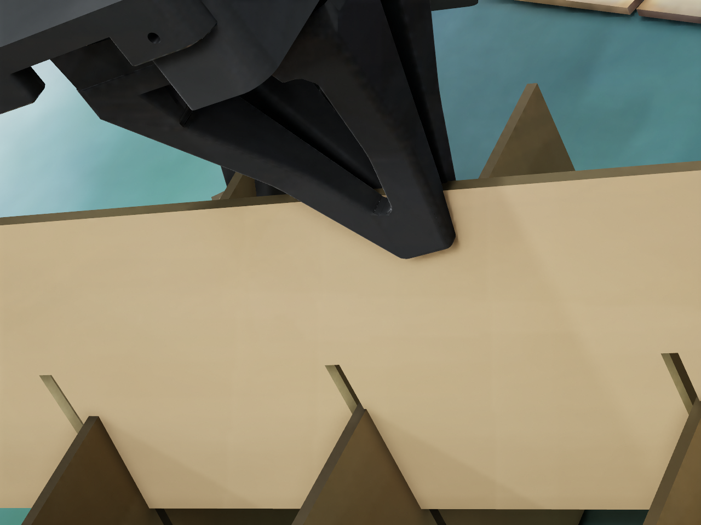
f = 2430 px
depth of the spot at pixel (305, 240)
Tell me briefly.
Roughly 532 millimetres from the viewpoint.
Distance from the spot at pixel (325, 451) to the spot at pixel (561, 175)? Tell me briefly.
Best guess: 122 millimetres.
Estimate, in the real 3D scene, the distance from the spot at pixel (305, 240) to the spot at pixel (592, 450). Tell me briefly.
~81 millimetres
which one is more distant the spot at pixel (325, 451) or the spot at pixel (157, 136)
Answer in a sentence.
The spot at pixel (325, 451) sits farther back.
